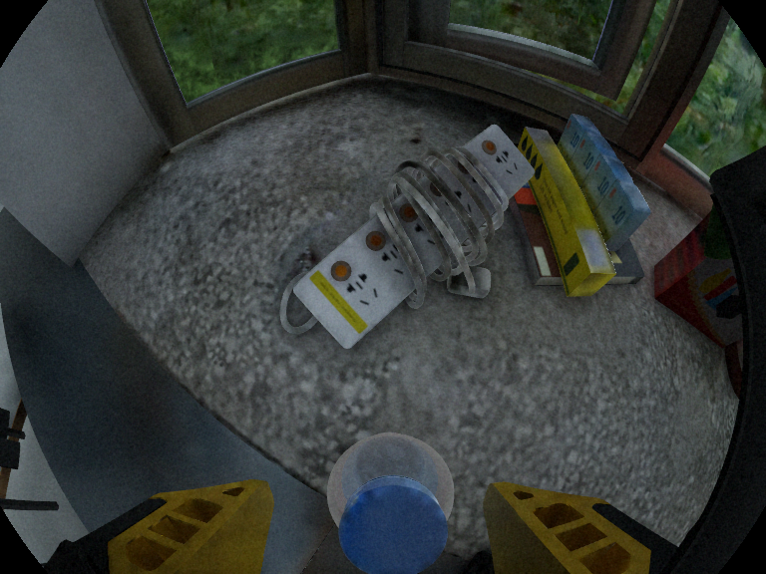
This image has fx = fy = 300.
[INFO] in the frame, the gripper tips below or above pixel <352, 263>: Below.
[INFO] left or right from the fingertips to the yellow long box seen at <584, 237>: Right.
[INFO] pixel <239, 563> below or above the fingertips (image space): Below.
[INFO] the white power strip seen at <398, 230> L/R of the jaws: Right.
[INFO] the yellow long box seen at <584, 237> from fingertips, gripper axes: 225 millimetres right; 72 millimetres up; 223 millimetres forward.
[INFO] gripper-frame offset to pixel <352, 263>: 27 millimetres left; 40 millimetres up; 221 millimetres forward.
